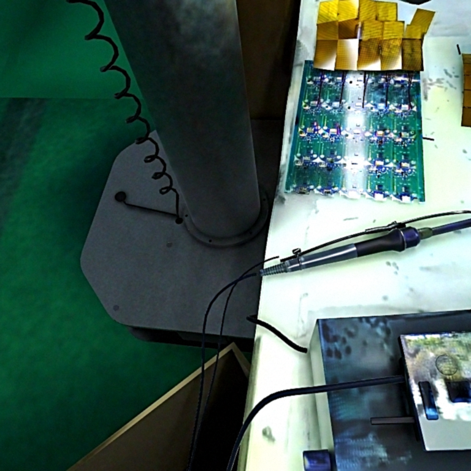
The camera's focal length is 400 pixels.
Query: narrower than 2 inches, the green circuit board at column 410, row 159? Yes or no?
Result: No.
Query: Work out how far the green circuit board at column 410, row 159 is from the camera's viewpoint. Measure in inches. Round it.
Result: 17 inches.
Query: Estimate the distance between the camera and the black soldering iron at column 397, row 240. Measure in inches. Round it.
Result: I'd estimate 15 inches.
